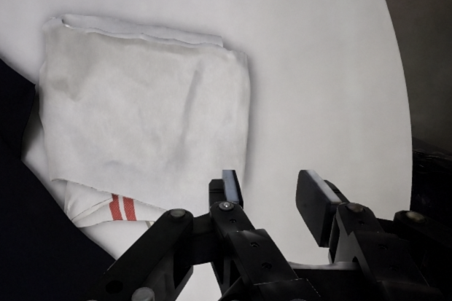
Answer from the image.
EE vertical move in image to aim at the white folded cloth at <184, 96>: up
jaw tips to the white folded cloth forward along the gripper's axis (centimeters): 10
pixel <273, 30> depth along approach from fingertips (centimeters): 10
end-effector offset to pixel <127, 29> (centimeters): 9 to the left, 8 up, 11 forward
pre-approach gripper alignment for pixel <273, 30> (centimeters): 2 to the right, 8 up
Hand cam up/down from the gripper's centerline for pixel <71, 242>: down
sideways move to the white folded cloth (centimeters): 5 to the left
pixel <71, 242> left/right of gripper: left
